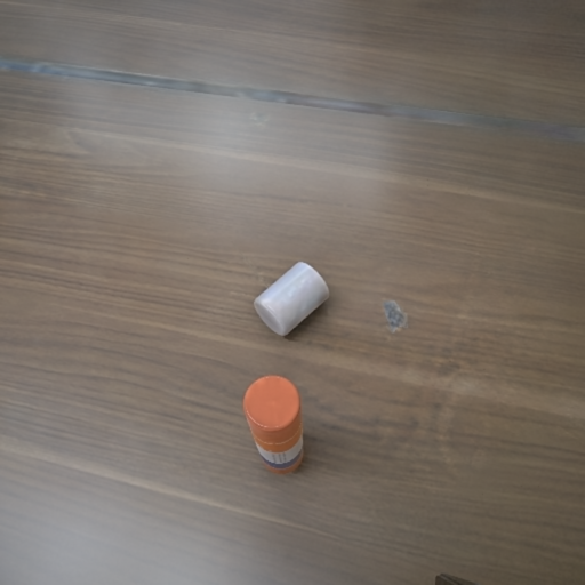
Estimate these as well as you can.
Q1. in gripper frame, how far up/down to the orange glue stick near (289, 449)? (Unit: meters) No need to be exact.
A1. 0.05 meters down.

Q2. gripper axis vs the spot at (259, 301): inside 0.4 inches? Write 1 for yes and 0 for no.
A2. 0

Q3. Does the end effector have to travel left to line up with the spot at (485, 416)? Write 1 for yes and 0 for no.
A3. 0

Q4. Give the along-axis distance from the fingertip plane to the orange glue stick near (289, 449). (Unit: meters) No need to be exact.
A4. Approx. 0.12 meters.

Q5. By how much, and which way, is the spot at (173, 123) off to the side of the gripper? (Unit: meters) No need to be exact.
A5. 0.11 meters left.

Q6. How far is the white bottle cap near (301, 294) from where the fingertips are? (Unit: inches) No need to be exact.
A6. Approx. 9 inches.

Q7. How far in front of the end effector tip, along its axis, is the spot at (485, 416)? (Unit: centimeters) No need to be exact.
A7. Approx. 18 centimeters.

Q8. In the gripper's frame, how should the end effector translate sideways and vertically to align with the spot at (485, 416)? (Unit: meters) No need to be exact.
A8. 0.13 meters right / 0.07 meters down.

